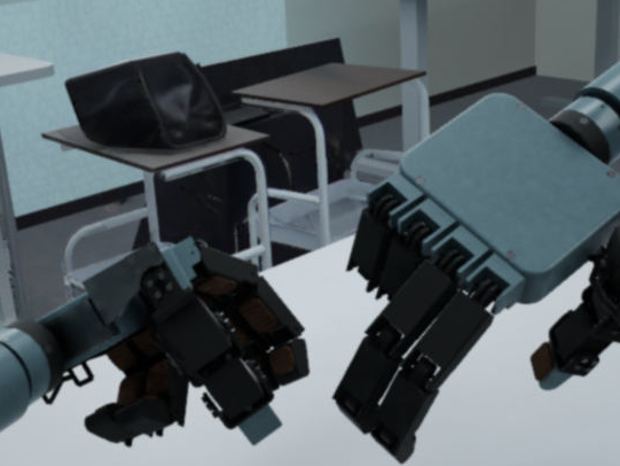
Range to pixel (221, 262) (mm)? Answer in JSON. Answer: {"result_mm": 664}
Depth of pixel (358, 336) from the viewer (mm)? Answer in JSON. Answer: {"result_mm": 1089}
Tell me which of pixel (436, 335) and pixel (348, 340) is more distant from the lens. Answer in JSON. Answer: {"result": "pixel (348, 340)"}
Can you tell how far pixel (350, 380) is from the camera (mm)? Answer in JSON. Answer: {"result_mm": 597}
Estimate the camera's range to pixel (593, 248). In mm, please. Answer in JSON. Answer: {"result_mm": 592}
Given 980 mm, is pixel (434, 212) nearer the camera than that? Answer in JSON. Answer: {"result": true}
